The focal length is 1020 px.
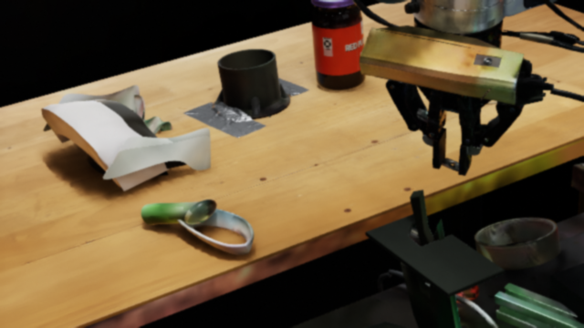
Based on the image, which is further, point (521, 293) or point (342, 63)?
point (342, 63)

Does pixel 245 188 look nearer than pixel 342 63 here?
Yes

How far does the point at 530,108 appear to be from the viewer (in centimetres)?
132.6

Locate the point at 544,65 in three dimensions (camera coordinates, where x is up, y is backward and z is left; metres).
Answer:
(0.141, -1.452, -0.360)

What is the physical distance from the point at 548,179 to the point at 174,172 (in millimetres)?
906

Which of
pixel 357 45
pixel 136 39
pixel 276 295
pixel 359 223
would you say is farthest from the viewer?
pixel 276 295

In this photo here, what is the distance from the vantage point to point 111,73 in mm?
1793

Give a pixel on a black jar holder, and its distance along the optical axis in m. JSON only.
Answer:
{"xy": [245, 84], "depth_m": 1.361}

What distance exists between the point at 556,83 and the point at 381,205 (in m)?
0.399

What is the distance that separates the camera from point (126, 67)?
1791 millimetres

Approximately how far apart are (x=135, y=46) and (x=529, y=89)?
107.7cm

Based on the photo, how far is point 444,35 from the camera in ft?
2.834

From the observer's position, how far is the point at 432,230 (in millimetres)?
2162

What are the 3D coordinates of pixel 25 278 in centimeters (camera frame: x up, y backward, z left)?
(-11.9, -106.1, 27.8)

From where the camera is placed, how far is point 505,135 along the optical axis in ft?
4.146

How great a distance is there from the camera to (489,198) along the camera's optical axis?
200.9 centimetres

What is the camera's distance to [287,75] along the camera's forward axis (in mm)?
1500

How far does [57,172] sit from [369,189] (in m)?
0.397

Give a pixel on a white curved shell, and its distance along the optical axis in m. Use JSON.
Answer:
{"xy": [130, 165], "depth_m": 1.188}
